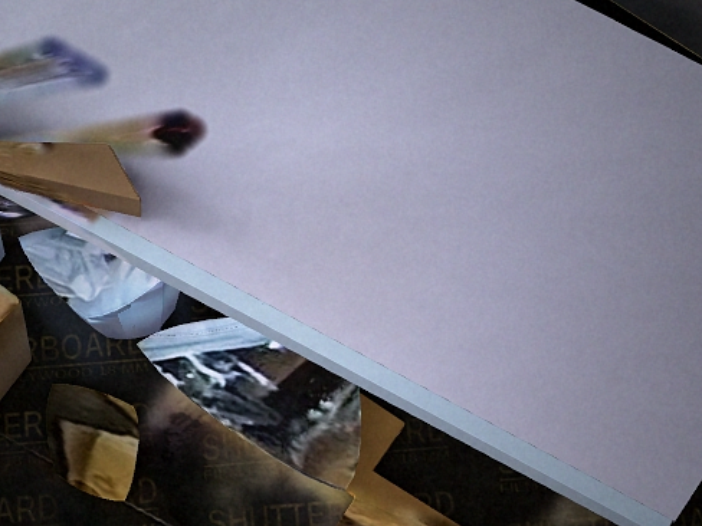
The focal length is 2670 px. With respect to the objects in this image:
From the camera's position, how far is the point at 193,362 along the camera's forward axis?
3.13 m

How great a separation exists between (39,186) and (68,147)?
0.172ft

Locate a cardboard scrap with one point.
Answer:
[97, 421]

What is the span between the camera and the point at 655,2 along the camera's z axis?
132.26 inches

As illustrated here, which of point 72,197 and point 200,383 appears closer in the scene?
point 72,197

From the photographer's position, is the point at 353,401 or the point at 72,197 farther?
the point at 353,401

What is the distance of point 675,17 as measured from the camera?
336.2cm

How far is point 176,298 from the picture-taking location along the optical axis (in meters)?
3.21

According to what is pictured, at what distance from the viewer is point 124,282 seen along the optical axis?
3062 millimetres

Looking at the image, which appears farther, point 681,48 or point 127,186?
point 681,48

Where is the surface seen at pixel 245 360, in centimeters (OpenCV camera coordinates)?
(-12.3, 11.3, 311.0)

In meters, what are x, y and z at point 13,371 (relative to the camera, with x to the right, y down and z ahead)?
(-0.404, 0.130, 3.195)

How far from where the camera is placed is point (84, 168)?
2.81 meters

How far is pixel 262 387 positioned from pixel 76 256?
26.9cm

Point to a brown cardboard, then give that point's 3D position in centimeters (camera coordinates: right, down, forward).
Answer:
(89, 164), at (-27.6, -10.4, 281.3)

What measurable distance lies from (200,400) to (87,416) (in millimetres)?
158

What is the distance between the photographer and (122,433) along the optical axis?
10.461 feet

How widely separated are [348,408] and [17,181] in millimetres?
496

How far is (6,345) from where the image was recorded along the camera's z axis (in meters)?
3.10
